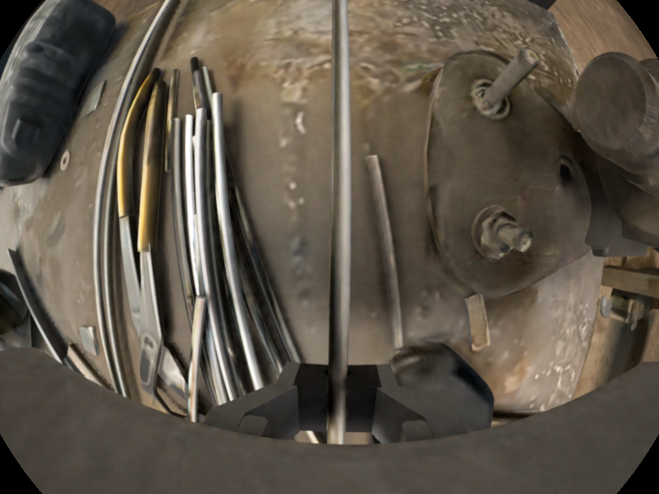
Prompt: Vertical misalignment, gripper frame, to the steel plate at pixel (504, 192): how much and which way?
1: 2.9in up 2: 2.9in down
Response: 1: 2.9in up

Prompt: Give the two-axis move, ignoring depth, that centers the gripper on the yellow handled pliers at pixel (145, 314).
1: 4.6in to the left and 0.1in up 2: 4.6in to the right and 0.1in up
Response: 1: 4.6in to the left and 0.1in up

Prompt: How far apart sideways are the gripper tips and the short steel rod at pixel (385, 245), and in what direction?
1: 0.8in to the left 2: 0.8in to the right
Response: 2: 0.8in to the right

